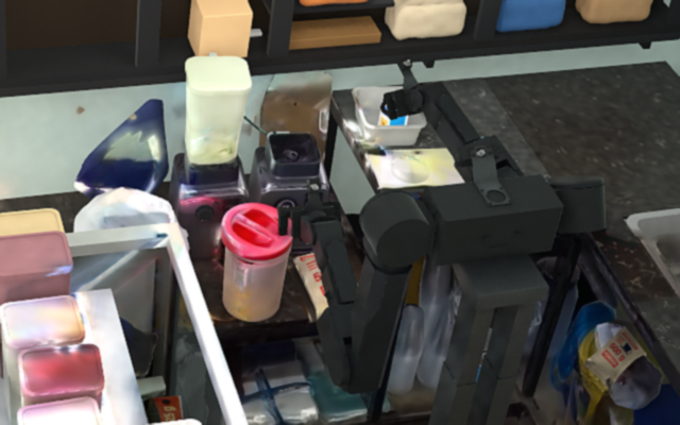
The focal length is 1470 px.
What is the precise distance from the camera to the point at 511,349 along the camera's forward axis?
9.960 ft

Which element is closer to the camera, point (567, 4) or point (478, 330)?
point (478, 330)

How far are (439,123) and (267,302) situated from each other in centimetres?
58.4

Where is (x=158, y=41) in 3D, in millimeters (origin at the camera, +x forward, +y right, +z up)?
(3416, -420, 395)

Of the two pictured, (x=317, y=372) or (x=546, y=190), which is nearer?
(x=546, y=190)

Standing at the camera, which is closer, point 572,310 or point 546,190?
point 546,190

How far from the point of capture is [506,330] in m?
3.024

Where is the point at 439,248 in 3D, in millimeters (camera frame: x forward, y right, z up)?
(2904, 196, -70)

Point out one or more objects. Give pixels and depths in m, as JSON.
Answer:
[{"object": "blender jug", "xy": [205, 103], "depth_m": 3.359}, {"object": "flat brown carton", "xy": [327, 37], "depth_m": 3.599}]

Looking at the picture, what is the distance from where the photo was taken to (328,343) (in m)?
3.123

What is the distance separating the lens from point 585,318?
148.99 inches

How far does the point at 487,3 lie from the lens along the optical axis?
144.07 inches

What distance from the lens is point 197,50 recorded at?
137.68 inches

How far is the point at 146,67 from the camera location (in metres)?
3.450

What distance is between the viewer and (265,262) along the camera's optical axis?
10.958 ft

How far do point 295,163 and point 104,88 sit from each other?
0.486 metres

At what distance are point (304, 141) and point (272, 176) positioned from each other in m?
0.149

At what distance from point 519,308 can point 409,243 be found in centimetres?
27.0
